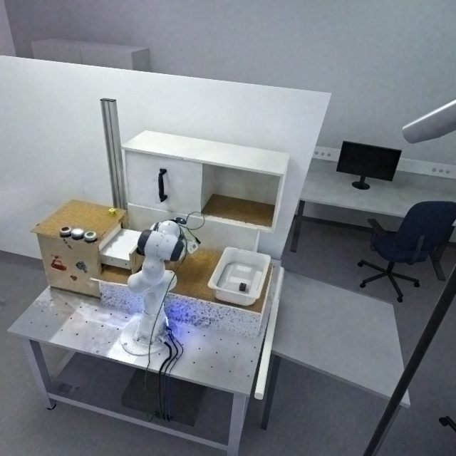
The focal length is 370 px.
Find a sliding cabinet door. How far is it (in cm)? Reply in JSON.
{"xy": [183, 189], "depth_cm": 232.4}
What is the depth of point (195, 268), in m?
2.328
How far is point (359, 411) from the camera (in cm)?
265.6
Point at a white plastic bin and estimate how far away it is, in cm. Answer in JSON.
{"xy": [236, 263], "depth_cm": 239.2}
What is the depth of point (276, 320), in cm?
226.4
